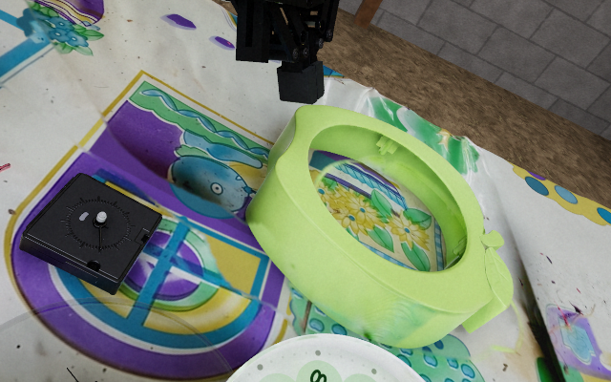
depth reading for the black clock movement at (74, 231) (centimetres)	22.7
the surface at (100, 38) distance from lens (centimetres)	34.1
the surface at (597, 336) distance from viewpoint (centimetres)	37.6
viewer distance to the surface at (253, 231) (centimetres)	29.2
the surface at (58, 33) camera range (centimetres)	32.6
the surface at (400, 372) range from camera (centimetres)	22.7
